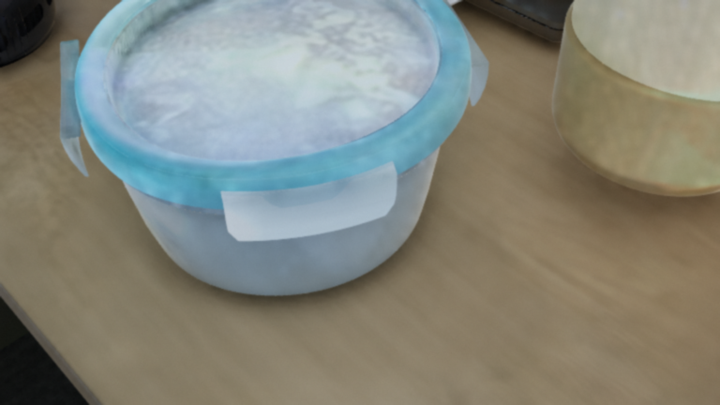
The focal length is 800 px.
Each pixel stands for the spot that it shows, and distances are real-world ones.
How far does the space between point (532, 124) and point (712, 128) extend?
0.124m

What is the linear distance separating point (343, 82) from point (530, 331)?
0.411 ft

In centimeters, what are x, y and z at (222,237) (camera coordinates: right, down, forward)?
(-5.1, 1.3, 29.5)

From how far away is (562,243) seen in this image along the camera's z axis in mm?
354

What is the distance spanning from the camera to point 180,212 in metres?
0.290

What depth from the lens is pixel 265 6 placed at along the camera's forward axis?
36.4 centimetres

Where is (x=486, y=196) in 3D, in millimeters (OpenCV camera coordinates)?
(60, -3, 376)

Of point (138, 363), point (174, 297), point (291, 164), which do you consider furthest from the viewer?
point (174, 297)

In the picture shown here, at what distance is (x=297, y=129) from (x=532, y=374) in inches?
5.12

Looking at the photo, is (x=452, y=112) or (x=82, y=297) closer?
(x=452, y=112)

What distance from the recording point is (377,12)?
354 mm

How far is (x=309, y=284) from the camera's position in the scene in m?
0.324

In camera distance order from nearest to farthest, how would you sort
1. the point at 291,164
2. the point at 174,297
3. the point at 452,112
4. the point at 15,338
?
1. the point at 291,164
2. the point at 452,112
3. the point at 174,297
4. the point at 15,338

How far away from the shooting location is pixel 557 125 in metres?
0.346

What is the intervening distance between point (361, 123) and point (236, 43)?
0.081 m

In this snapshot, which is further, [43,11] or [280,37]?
[43,11]

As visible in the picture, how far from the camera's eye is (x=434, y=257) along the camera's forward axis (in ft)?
1.148

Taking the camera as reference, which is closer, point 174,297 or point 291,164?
point 291,164

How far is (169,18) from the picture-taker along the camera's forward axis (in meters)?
0.360

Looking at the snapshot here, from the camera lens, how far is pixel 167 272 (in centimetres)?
34.7

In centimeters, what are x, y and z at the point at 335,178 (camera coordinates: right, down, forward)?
(-0.8, -0.8, 26.8)

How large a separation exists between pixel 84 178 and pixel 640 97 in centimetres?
26.0

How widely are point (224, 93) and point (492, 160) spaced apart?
0.144 metres
